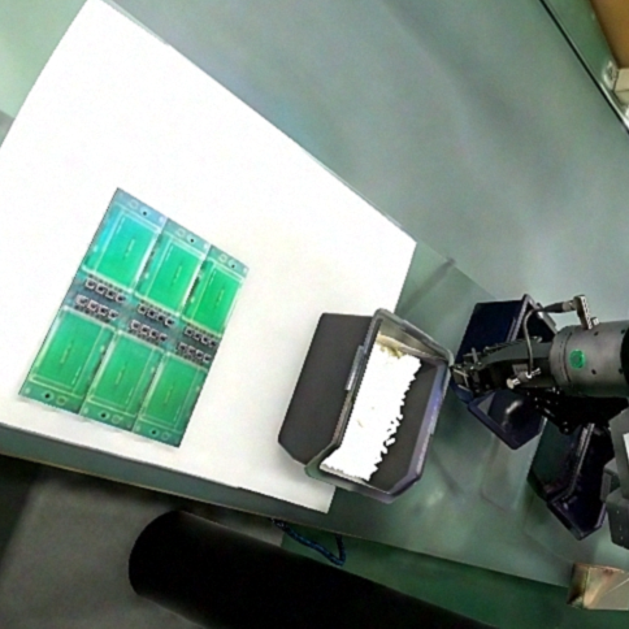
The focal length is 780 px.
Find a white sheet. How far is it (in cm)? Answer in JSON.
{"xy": [134, 95], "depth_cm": 57.4}
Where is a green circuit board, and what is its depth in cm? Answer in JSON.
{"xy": [182, 350], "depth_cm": 60.4}
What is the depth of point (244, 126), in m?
0.657
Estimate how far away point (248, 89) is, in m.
0.668
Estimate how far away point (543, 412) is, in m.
0.878
